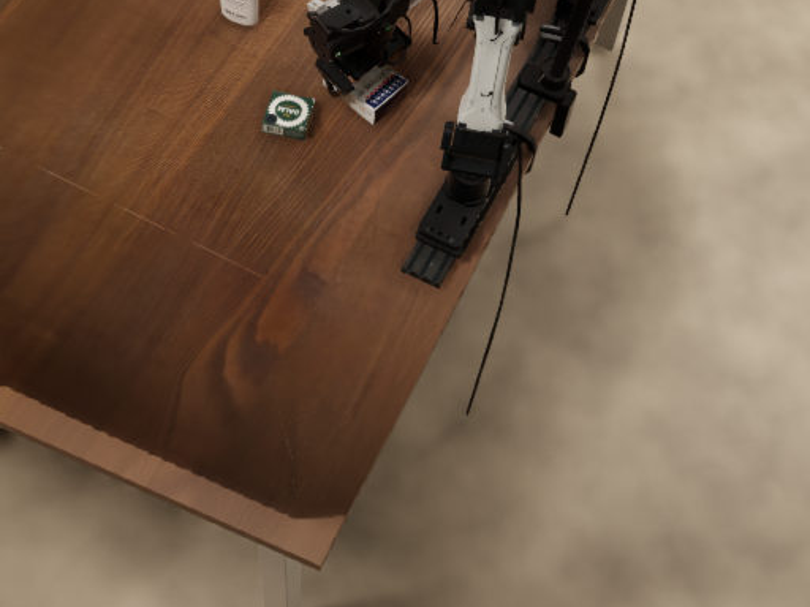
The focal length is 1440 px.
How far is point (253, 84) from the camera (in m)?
2.212
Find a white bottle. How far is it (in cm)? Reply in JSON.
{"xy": [236, 5], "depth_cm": 222.5}
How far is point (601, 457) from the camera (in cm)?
278.7
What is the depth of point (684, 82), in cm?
329.7
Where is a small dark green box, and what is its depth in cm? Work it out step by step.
Position in the image: (287, 116)
Edges: (266, 110), (311, 120)
Size in the image = √((311 - 266)² + (120 - 110)²) = 46 px
True size ≈ 6.9 cm
Depth = focal length × true size / size in the image = 1440 × 6.9 / 46 = 216.0 cm
